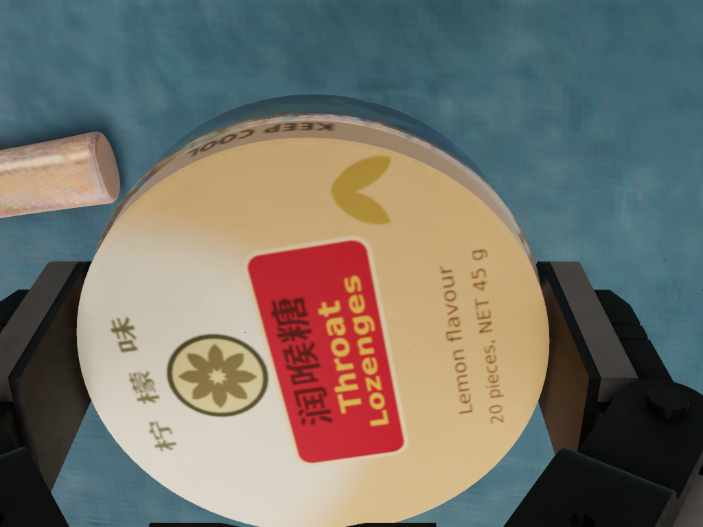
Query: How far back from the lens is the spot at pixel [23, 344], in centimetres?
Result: 12.0 centimetres or so.
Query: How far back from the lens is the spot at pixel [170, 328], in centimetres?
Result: 13.3 centimetres or so.
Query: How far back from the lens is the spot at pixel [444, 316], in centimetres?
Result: 13.2 centimetres or so.
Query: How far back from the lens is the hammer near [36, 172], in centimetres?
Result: 30.8 centimetres or so.
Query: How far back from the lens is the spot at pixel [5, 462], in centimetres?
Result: 8.9 centimetres or so.
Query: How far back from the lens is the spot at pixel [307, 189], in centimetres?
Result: 12.2 centimetres or so.
